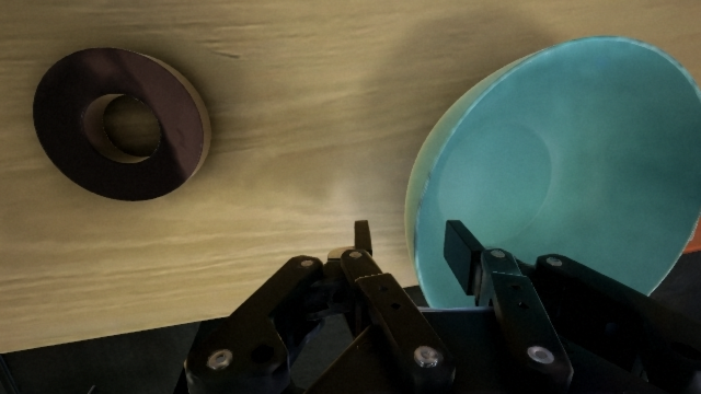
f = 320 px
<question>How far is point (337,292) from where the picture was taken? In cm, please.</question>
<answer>12.2</answer>
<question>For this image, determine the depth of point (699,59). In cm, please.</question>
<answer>22.8</answer>
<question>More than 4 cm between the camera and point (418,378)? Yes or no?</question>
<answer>yes</answer>
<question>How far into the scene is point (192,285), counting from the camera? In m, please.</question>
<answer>0.212</answer>
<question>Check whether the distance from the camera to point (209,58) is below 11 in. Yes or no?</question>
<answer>yes</answer>
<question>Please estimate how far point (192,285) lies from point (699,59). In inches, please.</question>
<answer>15.1</answer>
